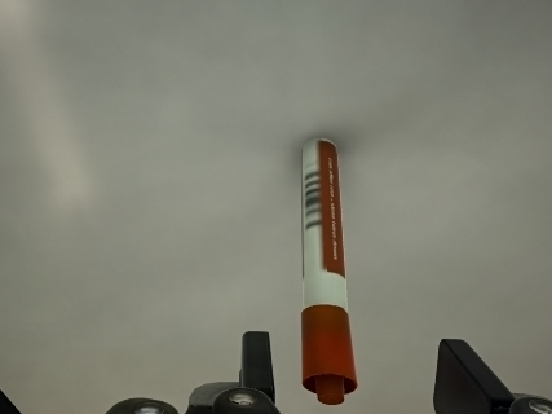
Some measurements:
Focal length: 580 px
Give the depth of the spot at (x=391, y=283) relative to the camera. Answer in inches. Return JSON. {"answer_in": 14.6}
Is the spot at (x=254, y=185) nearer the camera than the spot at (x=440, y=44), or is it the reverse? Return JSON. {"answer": "spot at (x=440, y=44)"}
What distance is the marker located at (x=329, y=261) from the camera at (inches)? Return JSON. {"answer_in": 9.0}
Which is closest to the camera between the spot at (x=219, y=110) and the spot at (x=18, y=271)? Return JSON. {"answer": "spot at (x=219, y=110)"}
